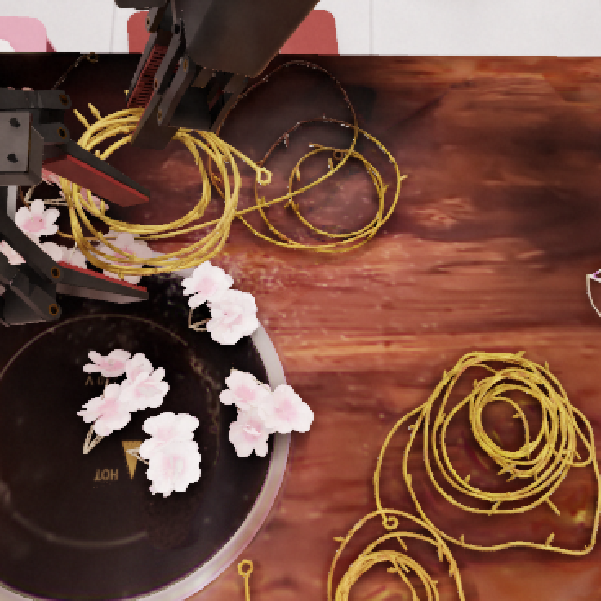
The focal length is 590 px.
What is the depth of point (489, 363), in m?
0.545
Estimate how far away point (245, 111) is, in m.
0.560
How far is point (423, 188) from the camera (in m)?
0.567
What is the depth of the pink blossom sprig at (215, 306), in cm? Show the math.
Physical size ~ 7.1 cm
Edges: (184, 280), (247, 334)
Size in the image = sqrt((247 - 184)**2 + (334 - 280)**2) = 83 px
Depth = focal length * physical size / size in the image = 590 * 7.1 / 83 = 50.5 cm
